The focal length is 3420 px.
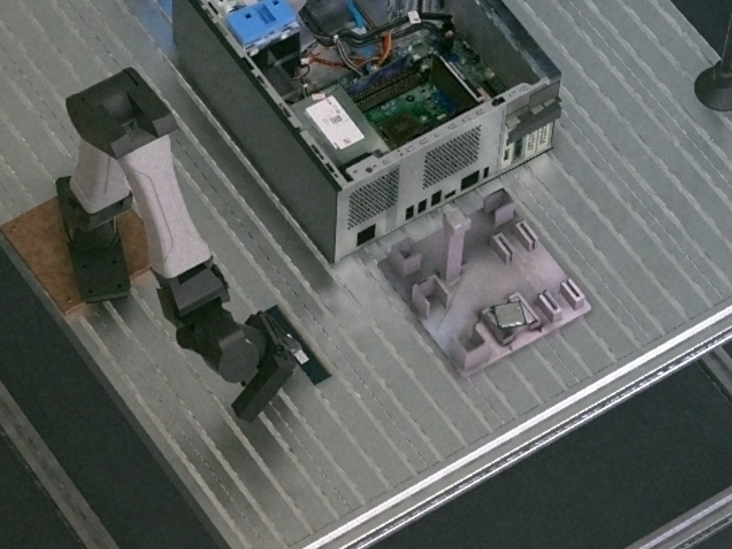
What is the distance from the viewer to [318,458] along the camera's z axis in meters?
4.447

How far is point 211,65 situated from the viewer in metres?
4.677

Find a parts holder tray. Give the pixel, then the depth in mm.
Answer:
[505,251], 4600 mm

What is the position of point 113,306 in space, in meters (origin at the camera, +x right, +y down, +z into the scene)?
(-0.337, 0.043, 4.564)

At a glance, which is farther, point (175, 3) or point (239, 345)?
point (175, 3)

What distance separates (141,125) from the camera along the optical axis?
4232 millimetres

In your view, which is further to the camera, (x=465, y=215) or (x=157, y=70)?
(x=157, y=70)

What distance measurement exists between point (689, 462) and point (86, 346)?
120.5 centimetres

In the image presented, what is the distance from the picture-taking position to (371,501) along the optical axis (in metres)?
4.415

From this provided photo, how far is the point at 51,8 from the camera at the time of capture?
4.834m

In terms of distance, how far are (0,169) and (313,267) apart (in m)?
0.455

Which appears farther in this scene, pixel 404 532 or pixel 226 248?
pixel 404 532

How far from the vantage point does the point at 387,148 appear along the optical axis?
4528 millimetres

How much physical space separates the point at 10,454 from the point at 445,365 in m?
1.021

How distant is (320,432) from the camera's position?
175.90 inches

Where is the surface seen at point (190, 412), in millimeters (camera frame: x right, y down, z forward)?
(-230, 181, 4480)

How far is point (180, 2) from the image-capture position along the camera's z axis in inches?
183.82

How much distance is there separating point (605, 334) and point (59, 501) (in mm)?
965
